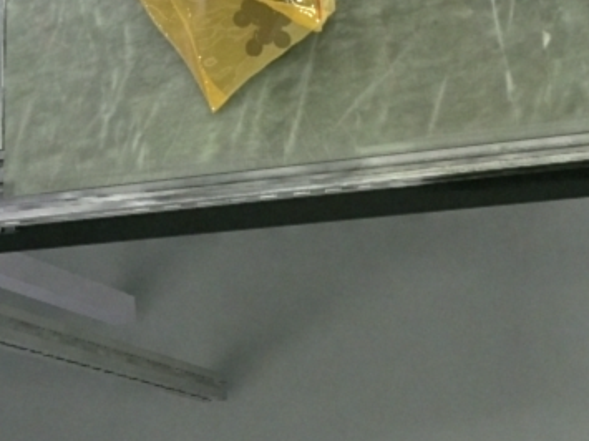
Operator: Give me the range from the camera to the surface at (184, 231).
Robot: It's 5.9 feet away.
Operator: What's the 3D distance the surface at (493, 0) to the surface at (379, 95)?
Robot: approx 0.5 feet
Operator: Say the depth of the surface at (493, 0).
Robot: I'd estimate 5.4 feet.
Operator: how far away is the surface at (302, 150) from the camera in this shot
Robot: It's roughly 5.6 feet from the lens.
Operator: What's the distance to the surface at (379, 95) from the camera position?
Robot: Estimated at 5.5 feet.
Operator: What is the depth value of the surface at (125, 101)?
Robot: 5.8 feet from the camera.
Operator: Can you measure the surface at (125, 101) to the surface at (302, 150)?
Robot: Just about 0.7 feet.
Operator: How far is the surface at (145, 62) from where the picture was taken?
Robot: 5.8 feet or so.
